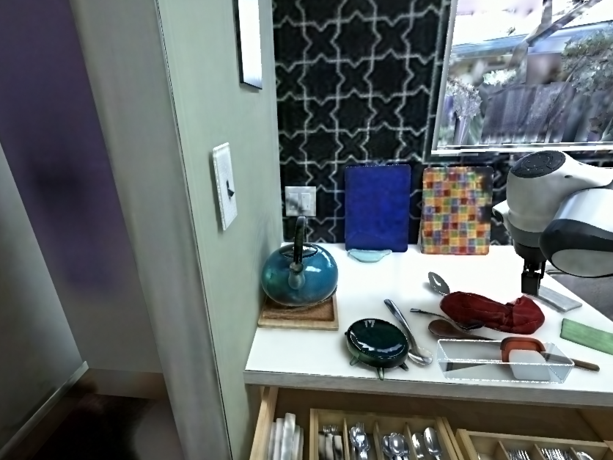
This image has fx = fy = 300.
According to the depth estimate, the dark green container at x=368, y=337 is 68.9 centimeters from the camera.
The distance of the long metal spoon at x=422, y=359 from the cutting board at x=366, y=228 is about 55.3 centimeters.
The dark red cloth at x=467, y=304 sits 81.1 centimeters from the camera.
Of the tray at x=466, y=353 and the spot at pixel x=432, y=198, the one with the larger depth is the spot at pixel x=432, y=198.
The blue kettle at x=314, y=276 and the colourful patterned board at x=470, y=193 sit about 69.8 centimeters from each other.
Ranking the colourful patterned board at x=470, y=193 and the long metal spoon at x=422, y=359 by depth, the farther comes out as the colourful patterned board.
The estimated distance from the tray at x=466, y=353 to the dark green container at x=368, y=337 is 19.9 centimeters.
